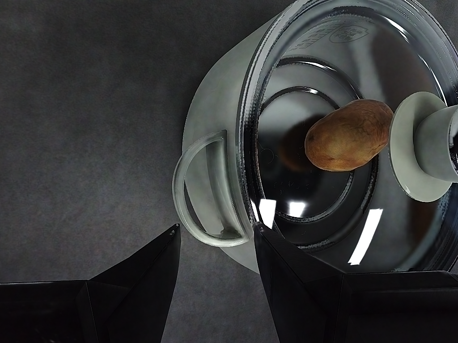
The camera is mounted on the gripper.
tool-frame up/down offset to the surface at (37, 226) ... 2 inches down
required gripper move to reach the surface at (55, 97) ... 5 inches to the left, 2 inches up and 5 inches forward
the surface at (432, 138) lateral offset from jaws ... 5 inches to the right
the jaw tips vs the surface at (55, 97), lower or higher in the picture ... lower
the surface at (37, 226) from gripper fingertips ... 7 inches
